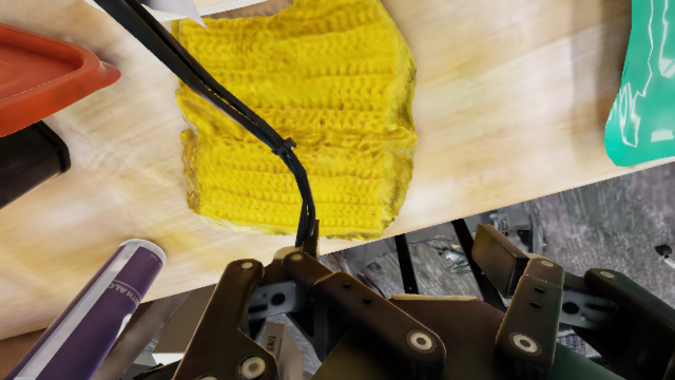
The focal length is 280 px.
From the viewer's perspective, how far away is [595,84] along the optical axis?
0.188 metres

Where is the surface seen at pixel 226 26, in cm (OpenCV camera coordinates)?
(-6.7, -9.8, 16.7)

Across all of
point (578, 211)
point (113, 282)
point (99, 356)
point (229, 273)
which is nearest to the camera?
point (229, 273)

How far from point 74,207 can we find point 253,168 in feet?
0.615

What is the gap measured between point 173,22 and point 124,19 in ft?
0.404

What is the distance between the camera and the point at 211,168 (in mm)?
223

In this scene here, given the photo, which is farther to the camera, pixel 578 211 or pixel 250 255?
pixel 578 211

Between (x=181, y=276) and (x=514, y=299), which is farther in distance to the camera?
(x=181, y=276)

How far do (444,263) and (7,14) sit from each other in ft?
6.269

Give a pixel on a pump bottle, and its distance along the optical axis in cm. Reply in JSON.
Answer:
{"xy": [107, 291], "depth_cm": 23.4}

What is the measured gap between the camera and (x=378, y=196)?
0.237m

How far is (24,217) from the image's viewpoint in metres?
0.270

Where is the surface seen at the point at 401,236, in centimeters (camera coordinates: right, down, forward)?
(28.8, 21.2, 125.2)

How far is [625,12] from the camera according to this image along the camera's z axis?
163 mm

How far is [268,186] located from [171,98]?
9.4 cm

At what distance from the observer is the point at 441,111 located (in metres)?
0.200

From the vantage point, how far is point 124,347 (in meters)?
0.409

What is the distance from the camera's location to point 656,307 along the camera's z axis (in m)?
0.088
